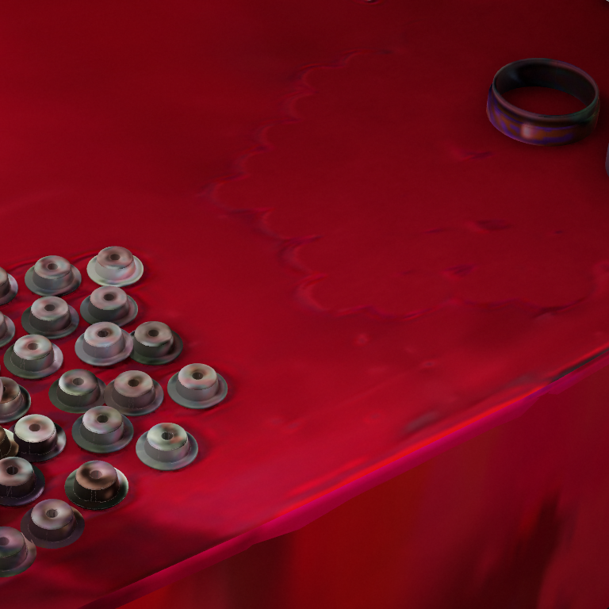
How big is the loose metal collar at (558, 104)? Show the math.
Actual size ≈ 7.3 cm
Endpoints: (488, 94), (599, 110)
Apparent size = sqrt((599 - 488)^2 + (110 - 94)^2) = 112 px
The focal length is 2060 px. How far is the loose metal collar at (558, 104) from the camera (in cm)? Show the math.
Depth = focal length * actual size / apparent size = 2060 * 7.3 / 112 = 134.3 cm
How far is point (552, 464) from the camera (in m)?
1.217
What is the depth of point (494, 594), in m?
1.265
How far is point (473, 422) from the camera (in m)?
1.139
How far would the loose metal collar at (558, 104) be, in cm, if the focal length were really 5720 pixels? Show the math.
Depth = focal length * actual size / apparent size = 5720 * 7.3 / 112 = 372.8 cm
